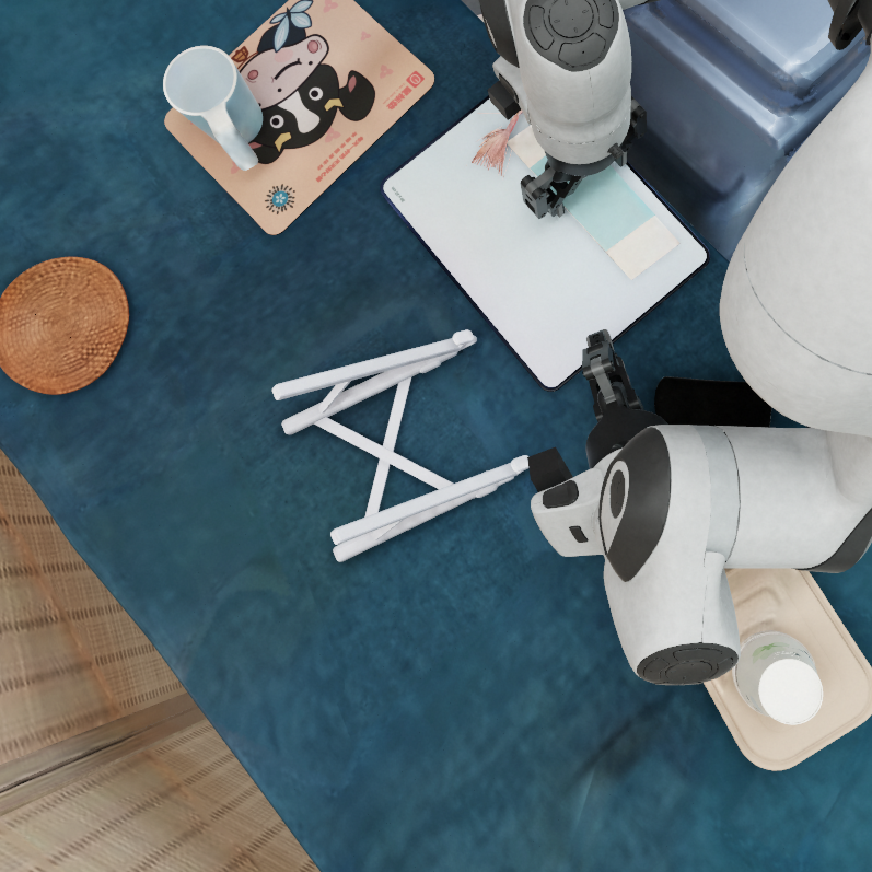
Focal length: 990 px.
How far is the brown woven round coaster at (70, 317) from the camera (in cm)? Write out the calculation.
Physical span ≈ 15.2 cm
Edges: (60, 257), (60, 393)
Span in the image = 393 - 257 = 136 px
Distance = focal length · physical span / span in the image = 990 · 15.2 / 136 = 110.6 cm
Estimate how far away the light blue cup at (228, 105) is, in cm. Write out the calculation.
Physical span ≈ 11.7 cm
Edges: (175, 57), (258, 133)
Span in the image = √((258 - 175)² + (133 - 57)²) = 113 px
Distance = focal length · physical span / span in the image = 990 · 11.7 / 113 = 102.5 cm
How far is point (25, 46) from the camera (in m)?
1.15
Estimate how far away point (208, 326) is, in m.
1.06
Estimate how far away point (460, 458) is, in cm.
100.2
